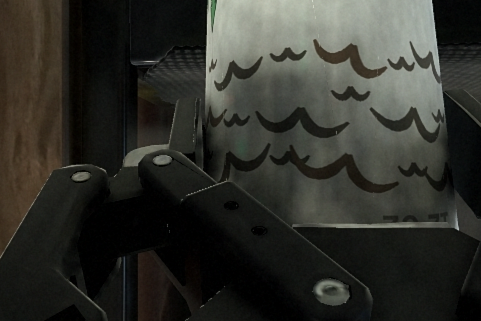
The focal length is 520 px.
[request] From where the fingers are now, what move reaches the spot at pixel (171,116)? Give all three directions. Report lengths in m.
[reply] left by 0.070m; down by 0.132m; forward by 0.277m
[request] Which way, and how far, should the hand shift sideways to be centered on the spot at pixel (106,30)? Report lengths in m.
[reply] left by 0.090m
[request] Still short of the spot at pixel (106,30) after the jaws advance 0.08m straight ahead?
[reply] yes
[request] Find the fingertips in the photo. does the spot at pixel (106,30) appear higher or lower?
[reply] higher
